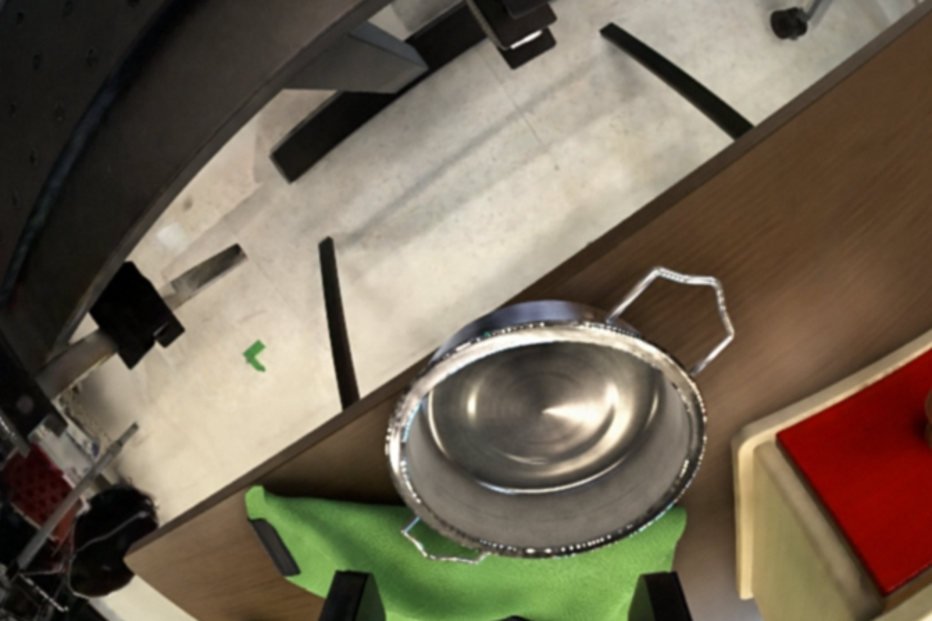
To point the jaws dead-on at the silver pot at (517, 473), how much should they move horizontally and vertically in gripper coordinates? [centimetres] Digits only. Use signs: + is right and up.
(0.4, -3.4)
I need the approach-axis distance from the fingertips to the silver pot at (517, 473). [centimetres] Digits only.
7.9
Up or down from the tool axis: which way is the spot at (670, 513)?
down
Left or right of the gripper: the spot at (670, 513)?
right
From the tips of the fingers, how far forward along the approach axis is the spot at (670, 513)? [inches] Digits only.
3.0
